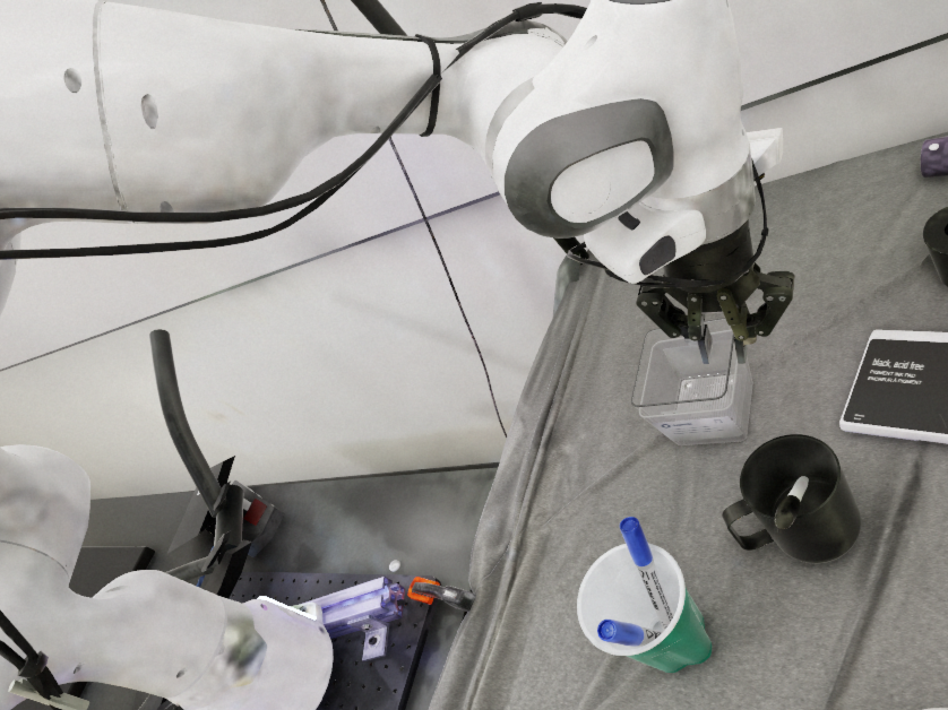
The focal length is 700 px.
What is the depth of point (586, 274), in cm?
103.6
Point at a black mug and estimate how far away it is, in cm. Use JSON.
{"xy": [828, 518], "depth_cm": 57.1}
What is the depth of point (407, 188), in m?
1.082
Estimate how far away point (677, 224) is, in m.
0.499
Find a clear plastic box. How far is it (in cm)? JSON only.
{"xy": [715, 422], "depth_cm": 71.3}
